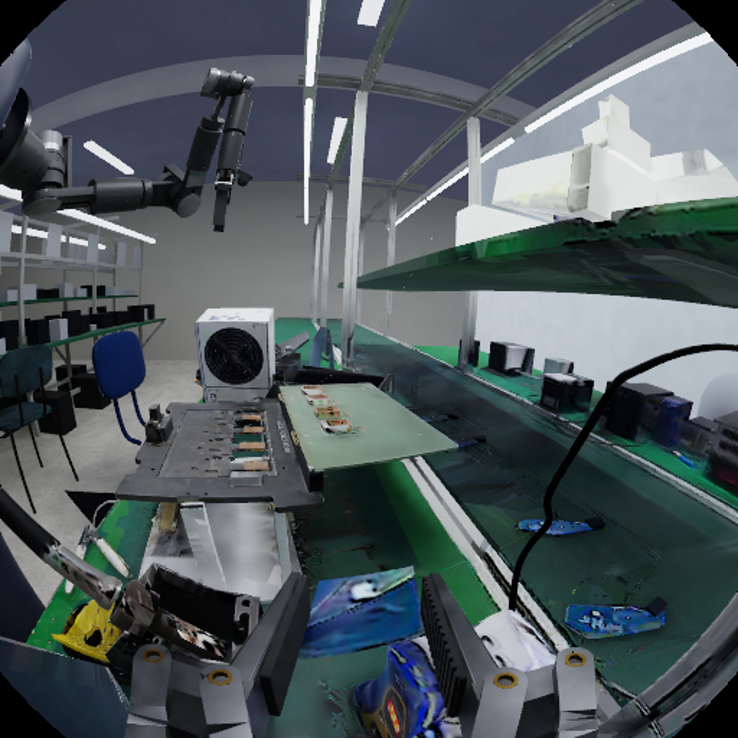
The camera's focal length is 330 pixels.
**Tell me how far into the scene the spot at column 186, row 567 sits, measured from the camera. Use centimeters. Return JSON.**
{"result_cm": 25.4}

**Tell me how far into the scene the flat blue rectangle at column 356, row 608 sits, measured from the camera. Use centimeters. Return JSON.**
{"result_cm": 11.5}

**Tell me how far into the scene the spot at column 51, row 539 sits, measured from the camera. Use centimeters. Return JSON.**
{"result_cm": 11.3}

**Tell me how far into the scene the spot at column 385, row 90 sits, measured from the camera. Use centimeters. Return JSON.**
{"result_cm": 99.7}

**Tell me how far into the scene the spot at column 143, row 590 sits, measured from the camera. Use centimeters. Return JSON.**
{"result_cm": 13.7}

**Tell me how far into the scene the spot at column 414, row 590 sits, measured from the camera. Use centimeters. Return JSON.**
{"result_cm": 12.3}

